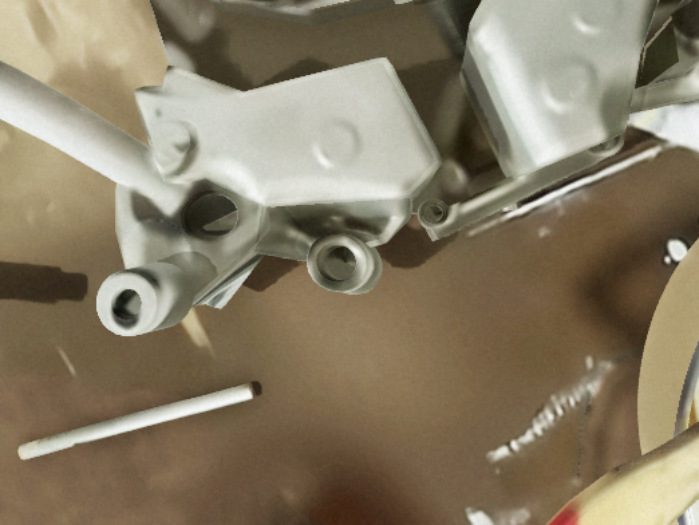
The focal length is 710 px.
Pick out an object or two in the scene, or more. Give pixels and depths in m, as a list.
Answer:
- paint brush (609, 516): 0.165 m

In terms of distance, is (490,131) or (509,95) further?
(490,131)

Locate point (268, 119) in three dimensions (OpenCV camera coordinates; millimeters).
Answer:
(-24, -42, 208)

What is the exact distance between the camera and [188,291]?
0.22 meters

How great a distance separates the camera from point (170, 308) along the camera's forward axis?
0.20 m

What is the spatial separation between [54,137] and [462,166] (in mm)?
140

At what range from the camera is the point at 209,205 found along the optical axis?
0.789 feet

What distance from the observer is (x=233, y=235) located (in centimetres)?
21.5

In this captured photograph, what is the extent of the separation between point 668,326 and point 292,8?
0.551 feet

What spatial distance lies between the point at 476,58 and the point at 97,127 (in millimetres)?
113

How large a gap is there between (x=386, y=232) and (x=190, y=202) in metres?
0.07

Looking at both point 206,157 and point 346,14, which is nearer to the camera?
point 206,157

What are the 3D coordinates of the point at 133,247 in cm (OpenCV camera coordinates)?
(-6.7, -0.5, 22.0)

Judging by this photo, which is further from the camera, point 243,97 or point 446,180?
point 446,180

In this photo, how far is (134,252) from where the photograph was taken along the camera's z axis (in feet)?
0.72

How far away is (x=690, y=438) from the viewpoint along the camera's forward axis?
0.18m

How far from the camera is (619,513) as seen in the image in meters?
0.17

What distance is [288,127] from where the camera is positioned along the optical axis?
0.21 meters
